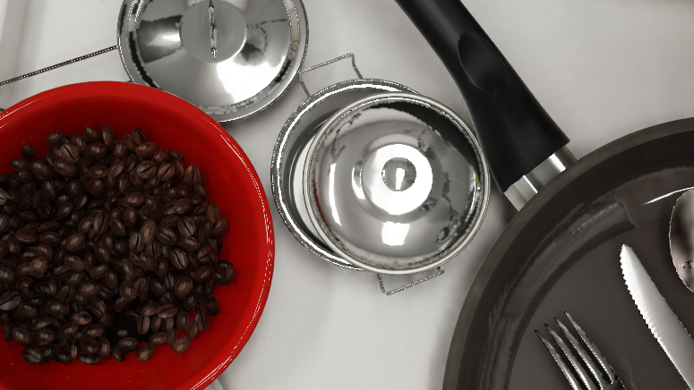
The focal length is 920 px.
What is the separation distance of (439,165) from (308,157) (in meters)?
0.066

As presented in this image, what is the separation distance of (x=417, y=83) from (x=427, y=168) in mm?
73

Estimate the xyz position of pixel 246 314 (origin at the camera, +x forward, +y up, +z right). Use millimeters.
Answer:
(428, -56, -47)

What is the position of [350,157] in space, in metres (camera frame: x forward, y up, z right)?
(0.456, 0.019, 0.002)

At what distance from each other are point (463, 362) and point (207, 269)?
0.443 ft

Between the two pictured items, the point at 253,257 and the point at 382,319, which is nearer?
the point at 253,257

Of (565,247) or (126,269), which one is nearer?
(126,269)

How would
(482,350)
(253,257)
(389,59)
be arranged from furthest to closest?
(389,59)
(482,350)
(253,257)

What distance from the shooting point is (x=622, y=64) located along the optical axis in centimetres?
51.7

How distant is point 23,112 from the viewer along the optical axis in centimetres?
43.6

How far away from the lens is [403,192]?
0.451m

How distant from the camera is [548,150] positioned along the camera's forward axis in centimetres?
45.5

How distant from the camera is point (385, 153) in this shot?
454 millimetres

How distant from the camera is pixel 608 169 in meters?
0.466

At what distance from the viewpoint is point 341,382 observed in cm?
47.7

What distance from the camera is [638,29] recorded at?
1.710 ft

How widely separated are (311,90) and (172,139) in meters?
0.083

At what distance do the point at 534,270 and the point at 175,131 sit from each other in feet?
0.657

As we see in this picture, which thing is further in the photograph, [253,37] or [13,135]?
[253,37]

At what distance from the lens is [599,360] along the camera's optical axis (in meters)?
0.469

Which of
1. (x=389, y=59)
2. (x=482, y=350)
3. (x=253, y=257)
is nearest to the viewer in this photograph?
(x=253, y=257)

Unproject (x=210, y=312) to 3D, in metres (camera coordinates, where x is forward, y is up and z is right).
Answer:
(0.459, -0.059, -0.068)

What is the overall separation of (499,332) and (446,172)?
9.1 cm
